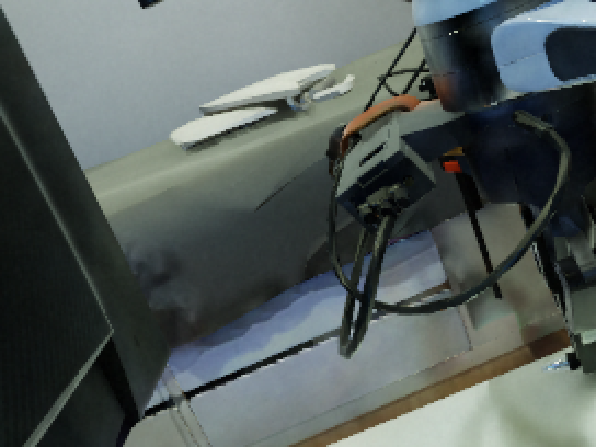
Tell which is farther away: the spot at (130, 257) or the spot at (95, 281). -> The spot at (130, 257).
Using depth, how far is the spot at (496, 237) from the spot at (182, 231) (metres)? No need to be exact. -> Around 0.8 m.
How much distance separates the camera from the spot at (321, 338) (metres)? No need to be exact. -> Around 1.7 m.
